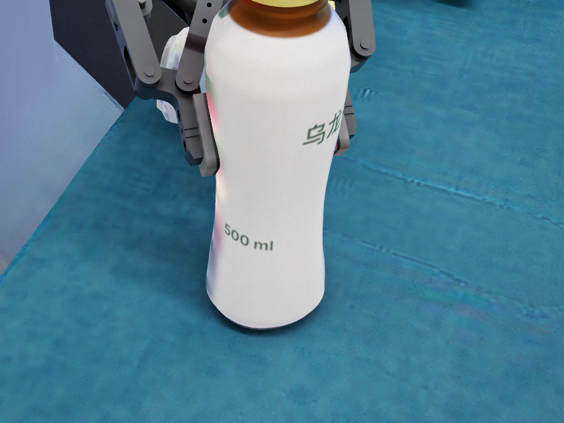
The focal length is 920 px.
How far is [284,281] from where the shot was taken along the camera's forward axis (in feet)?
1.59

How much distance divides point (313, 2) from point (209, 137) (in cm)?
8.9

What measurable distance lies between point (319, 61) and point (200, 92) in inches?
3.14

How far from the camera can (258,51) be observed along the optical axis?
1.300ft

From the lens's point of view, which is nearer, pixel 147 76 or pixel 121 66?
pixel 147 76

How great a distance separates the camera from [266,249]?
0.47m

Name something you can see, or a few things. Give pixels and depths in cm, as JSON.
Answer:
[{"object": "white bottle", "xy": [301, 66], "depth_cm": 39.7}]

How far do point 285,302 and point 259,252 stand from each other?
4.0cm

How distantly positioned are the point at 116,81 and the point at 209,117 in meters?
0.59

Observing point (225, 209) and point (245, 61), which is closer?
point (245, 61)

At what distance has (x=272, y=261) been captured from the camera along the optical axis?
0.48m

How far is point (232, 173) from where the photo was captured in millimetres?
446

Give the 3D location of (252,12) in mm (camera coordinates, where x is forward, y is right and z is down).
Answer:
(399, -13, -86)

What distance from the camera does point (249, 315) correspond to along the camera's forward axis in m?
0.50

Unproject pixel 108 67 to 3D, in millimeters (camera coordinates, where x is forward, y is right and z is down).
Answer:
(1005, -189, -158)

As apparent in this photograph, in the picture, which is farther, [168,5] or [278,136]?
[168,5]

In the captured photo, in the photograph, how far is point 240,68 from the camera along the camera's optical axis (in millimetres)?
401

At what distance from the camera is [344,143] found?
464mm
